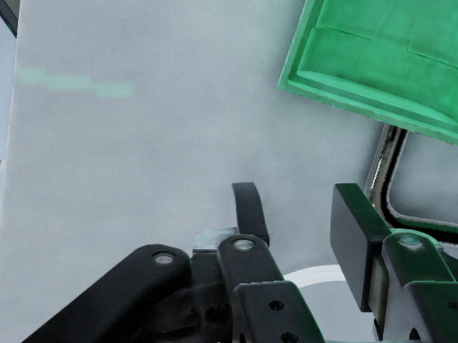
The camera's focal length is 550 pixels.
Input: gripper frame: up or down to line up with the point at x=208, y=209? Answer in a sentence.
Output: Go down.
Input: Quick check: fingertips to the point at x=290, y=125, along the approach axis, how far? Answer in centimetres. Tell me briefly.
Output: Approximately 7 centimeters.
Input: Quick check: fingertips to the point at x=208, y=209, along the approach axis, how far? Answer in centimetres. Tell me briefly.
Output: Approximately 6 centimeters.
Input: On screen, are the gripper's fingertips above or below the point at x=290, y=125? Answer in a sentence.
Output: In the shot, the gripper's fingertips are below the point at x=290, y=125.
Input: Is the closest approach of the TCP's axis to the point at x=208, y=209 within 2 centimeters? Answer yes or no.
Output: no
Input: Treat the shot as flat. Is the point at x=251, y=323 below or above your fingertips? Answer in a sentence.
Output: The point at x=251, y=323 appears below the fingertips in the shot.
